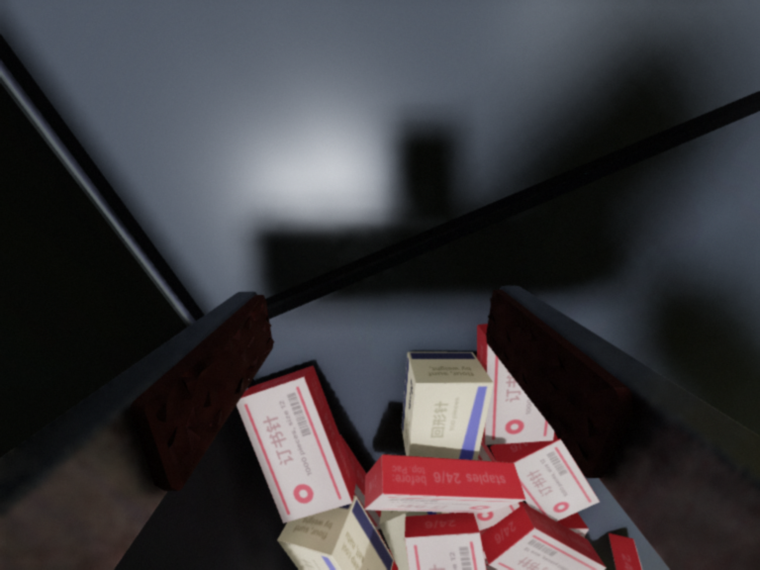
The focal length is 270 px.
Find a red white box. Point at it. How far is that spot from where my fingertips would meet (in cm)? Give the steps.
Where the fingertips would meet: pixel (379, 319), depth ≈ 7.5 cm
Red white box: pixel (417, 488), depth ≈ 11.5 cm
Ahead = object depth - fingertip depth = 11.5 - 7.5 = 4.0 cm
Right of the fingertips ≈ 1.6 cm
Down from the fingertips ≈ 7.9 cm
Total distance = √(ahead² + right² + down²) = √(4.0² + 1.6² + 7.9²) = 9.0 cm
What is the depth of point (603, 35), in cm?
10.1
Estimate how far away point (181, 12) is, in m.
0.094
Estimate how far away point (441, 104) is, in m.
0.107
